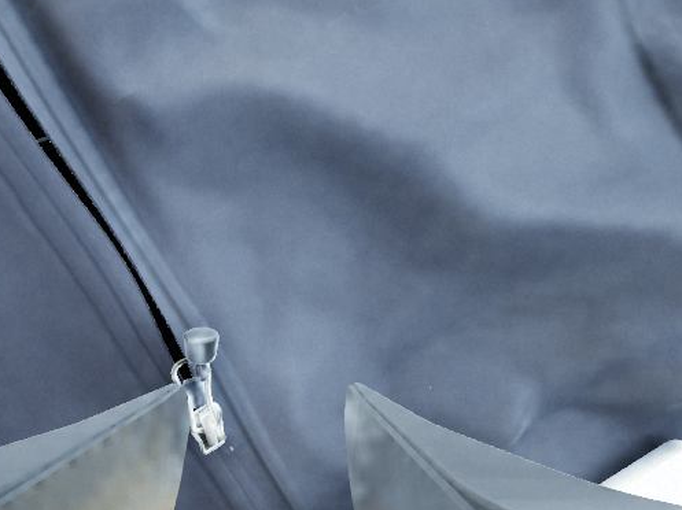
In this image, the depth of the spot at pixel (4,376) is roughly 15.3 cm.
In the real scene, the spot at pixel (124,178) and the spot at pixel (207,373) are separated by 5.9 cm, point to point.
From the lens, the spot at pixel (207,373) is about 14.5 cm away.
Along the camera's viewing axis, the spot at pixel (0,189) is 14.1 cm out.
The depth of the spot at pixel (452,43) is 16.1 cm.
